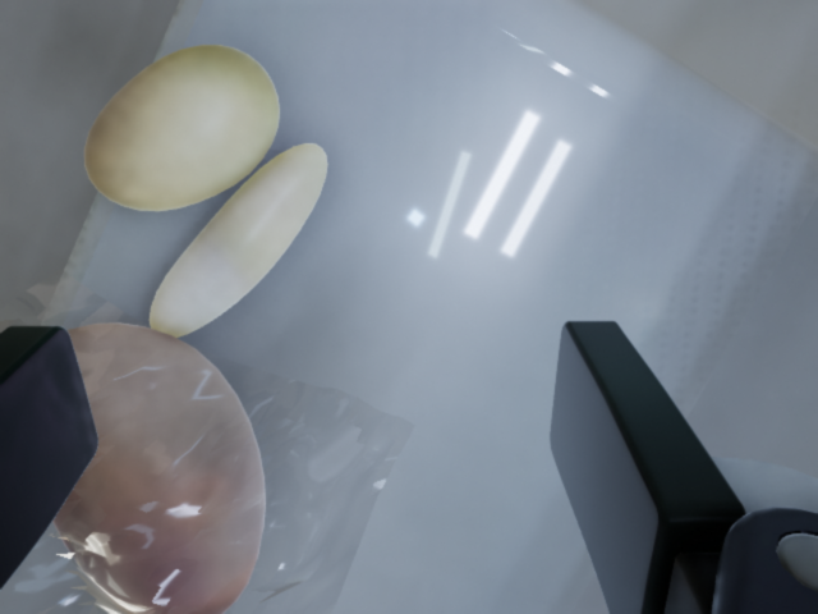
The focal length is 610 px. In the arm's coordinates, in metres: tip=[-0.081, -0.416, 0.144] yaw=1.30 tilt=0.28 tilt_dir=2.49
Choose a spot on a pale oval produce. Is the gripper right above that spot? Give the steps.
Pale oval produce: pixel (182, 125)
Where the gripper would land: (333, 278)
Offset right in the picture ≈ -0.033 m
Offset up in the picture ≈ 0.039 m
Picture right, in the arm's axes = (cos(yaw), sin(yaw)) = (cos(1.30), sin(1.30)) = (0.267, 0.964)
Picture up, in the arm's axes = (-sin(yaw), cos(yaw)) = (-0.964, 0.267)
Move = offset right * picture right + offset up * picture up = -0.033 * (0.267, 0.964) + 0.039 * (-0.964, 0.267) = (-0.046, -0.021) m
Goal = tip + move = (-0.081, -0.416) + (-0.046, -0.021) = (-0.127, -0.437) m
Distance to move = sqrt((-0.046)^2 + (-0.021)^2) = 0.051 m
Lined up (within 0.02 m)? 0.051 >= 0.02, so no
